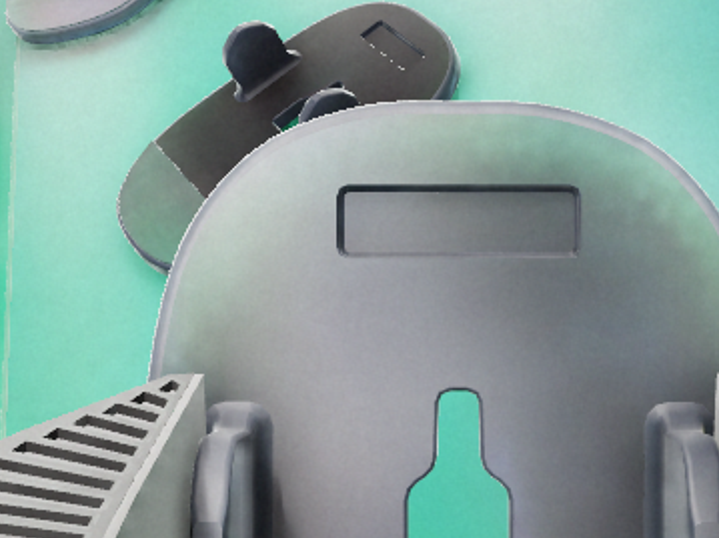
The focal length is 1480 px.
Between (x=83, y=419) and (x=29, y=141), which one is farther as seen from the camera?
(x=29, y=141)

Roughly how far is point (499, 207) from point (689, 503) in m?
0.049

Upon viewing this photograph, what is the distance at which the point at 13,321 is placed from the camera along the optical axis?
0.514 meters

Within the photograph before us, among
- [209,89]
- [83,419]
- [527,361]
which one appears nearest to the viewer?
[83,419]

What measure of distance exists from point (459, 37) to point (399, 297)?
0.330 metres

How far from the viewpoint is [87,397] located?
47.4cm

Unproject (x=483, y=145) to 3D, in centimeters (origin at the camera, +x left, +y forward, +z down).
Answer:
(-1.6, 19.7, -1.6)

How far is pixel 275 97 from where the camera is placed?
523 mm

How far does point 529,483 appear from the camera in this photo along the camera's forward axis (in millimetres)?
195

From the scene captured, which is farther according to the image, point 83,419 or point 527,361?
point 527,361

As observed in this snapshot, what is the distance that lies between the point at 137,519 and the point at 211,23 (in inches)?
17.67

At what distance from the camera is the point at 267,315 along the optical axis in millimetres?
198

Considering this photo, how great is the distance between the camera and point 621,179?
195 mm

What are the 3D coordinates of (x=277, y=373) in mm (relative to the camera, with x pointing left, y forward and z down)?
(11, 198, 14)

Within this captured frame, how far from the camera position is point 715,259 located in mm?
194

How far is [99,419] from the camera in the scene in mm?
174

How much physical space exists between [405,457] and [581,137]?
0.159ft

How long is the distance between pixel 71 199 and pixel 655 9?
21.9 centimetres

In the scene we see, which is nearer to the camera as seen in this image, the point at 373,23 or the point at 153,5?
the point at 373,23

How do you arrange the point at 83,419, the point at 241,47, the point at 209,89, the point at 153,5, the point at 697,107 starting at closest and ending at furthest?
the point at 83,419, the point at 697,107, the point at 241,47, the point at 209,89, the point at 153,5

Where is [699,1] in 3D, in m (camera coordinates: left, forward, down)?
(-0.110, 0.476, -0.087)

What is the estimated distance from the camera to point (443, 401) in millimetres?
412

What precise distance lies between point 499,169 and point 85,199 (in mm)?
366
